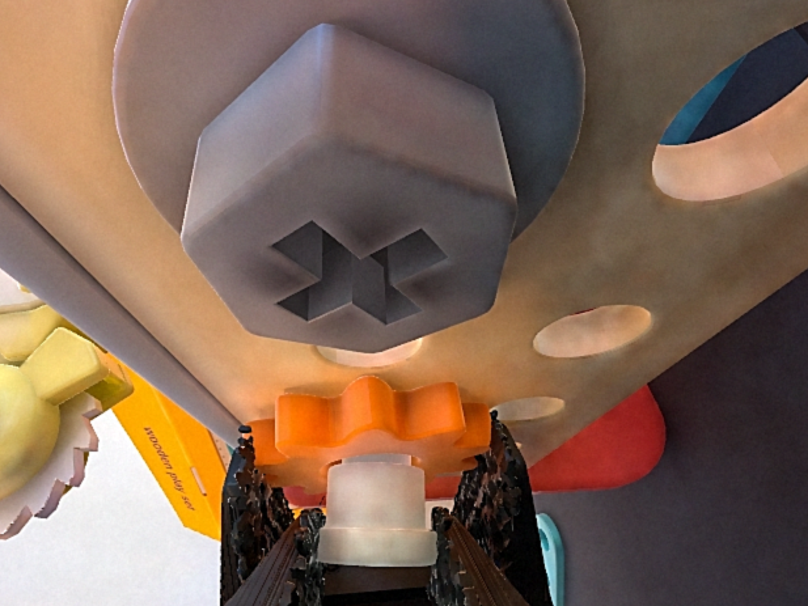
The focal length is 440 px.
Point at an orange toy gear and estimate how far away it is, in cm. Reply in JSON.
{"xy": [366, 418], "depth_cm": 7.3}
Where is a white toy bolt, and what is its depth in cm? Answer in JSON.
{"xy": [363, 515], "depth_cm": 8.3}
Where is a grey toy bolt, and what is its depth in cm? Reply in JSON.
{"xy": [355, 28], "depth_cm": 2.5}
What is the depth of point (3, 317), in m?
0.16
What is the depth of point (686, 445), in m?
0.16
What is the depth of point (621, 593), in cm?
23.2
